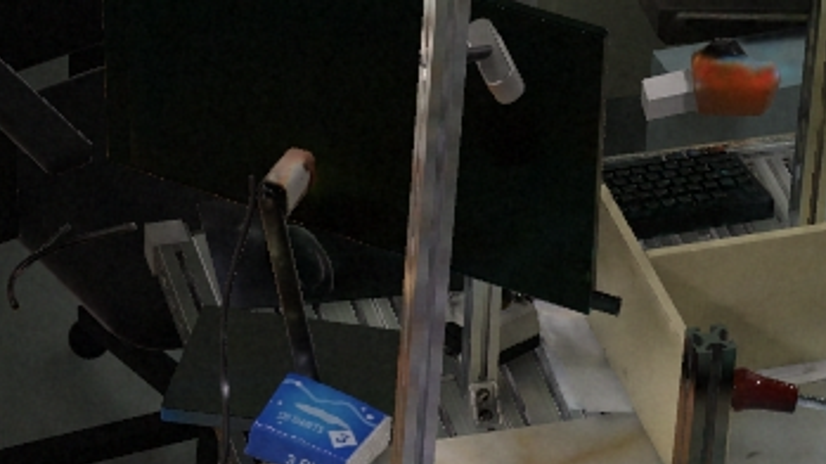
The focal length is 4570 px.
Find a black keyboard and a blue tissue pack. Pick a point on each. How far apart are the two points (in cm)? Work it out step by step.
Black keyboard: pixel (661, 185), depth ≈ 486.5 cm
Blue tissue pack: pixel (292, 432), depth ≈ 449.1 cm
Gap in the image plane ≈ 48.0 cm
Depth gap = 486.5 - 449.1 = 37.4 cm
Total distance = √(gap in the image plane² + depth gap²) = √(48.0² + 37.4²) = 60.9 cm
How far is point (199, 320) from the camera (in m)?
4.692
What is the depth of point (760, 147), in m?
4.944
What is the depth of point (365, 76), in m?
4.367
